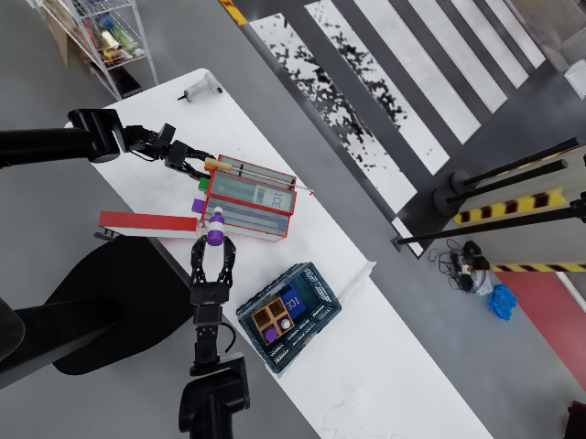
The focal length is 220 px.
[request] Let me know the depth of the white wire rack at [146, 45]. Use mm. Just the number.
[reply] 1232
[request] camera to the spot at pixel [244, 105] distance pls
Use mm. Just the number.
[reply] 1868
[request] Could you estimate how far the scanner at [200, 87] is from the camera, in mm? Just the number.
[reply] 911
